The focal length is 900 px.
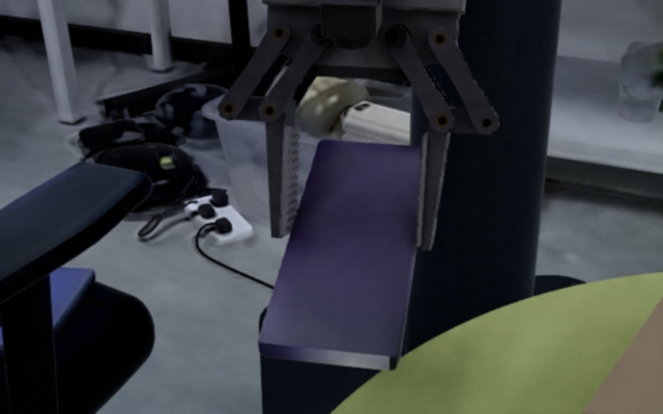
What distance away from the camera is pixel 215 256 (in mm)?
2004

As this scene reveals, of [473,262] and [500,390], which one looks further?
[473,262]

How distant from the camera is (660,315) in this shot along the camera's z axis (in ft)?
1.51

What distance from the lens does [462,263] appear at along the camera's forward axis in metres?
1.01

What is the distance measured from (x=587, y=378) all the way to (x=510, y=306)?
0.07 metres

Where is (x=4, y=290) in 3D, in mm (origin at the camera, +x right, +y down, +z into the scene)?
(-244, 62, 674)

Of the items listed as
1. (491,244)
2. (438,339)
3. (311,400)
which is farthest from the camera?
(311,400)

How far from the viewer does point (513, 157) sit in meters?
0.95

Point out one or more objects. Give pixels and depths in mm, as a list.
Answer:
- dark purple flat box (356, 320): 400 mm

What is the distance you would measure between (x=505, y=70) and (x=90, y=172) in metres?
0.41

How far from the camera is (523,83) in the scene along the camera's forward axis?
91.3 centimetres

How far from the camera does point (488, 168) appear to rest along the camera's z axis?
0.95 m

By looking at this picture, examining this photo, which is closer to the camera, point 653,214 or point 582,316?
point 582,316

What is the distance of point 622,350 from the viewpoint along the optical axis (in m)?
0.50

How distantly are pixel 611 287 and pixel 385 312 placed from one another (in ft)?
0.70

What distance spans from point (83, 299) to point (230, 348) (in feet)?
2.36

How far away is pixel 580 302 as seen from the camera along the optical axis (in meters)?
0.54

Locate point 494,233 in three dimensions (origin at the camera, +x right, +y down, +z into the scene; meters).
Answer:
(0.179, 0.029, 0.988)
